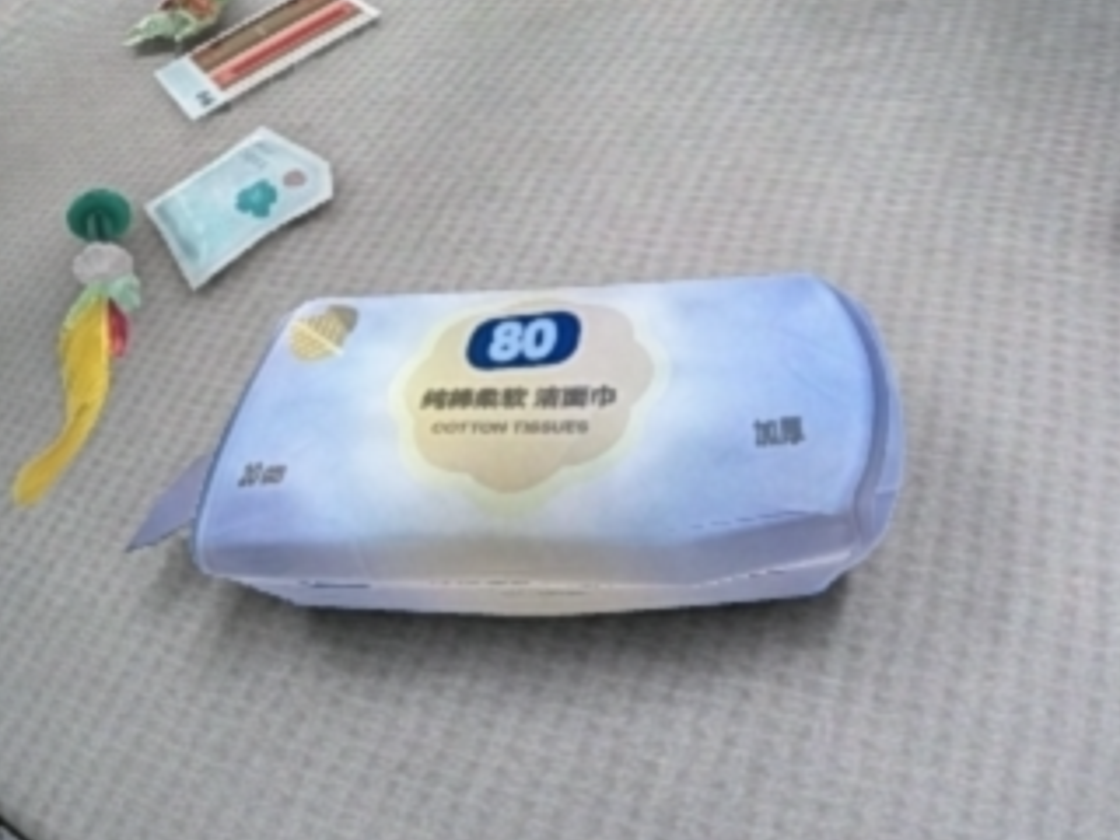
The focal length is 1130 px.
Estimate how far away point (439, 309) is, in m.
0.382
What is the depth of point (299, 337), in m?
0.396
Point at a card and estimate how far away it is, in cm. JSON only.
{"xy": [239, 64], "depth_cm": 71.6}
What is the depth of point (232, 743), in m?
0.369
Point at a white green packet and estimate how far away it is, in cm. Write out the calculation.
Position in the image: (260, 176)
Edge pixels: (168, 247), (311, 152)
Size in the image = √((311 - 168)² + (247 - 152)²) = 172 px
True size ≈ 9.3 cm
Distance from the camera = focal length · true size / size in the image = 1130 · 9.3 / 172 = 61.1 cm
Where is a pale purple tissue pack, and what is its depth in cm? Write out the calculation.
Position in the image: (337, 411)
Edge pixels: (504, 290), (521, 615)
Size in the image = √((521 - 504)² + (615 - 290)²) = 325 px
True size ≈ 11.0 cm
Distance from the camera = focal length · true size / size in the image = 1130 · 11.0 / 325 = 38.2 cm
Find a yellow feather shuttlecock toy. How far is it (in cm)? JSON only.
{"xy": [89, 334], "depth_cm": 54.8}
